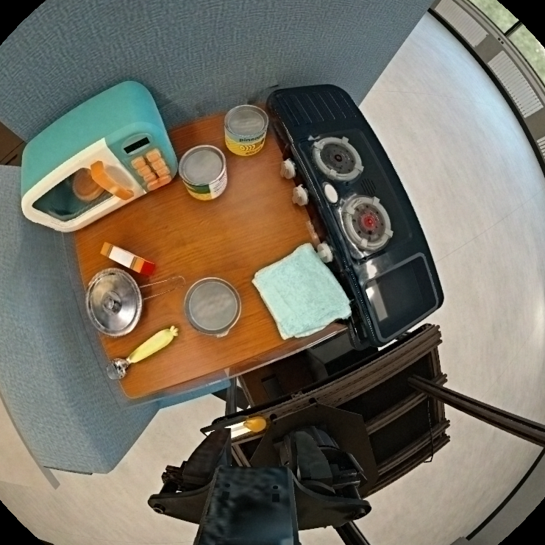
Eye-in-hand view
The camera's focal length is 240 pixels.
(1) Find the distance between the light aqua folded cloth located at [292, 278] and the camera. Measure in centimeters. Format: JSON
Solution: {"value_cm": 35.6}
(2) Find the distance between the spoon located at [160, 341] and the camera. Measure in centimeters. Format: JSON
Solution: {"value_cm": 31.1}
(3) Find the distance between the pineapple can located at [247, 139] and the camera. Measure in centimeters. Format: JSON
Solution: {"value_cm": 32.2}
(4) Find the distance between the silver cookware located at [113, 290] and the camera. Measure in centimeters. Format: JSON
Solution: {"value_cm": 29.7}
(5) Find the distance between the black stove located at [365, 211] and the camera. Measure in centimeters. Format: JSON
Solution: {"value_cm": 34.4}
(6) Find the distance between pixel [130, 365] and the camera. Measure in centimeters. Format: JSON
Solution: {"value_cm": 31.9}
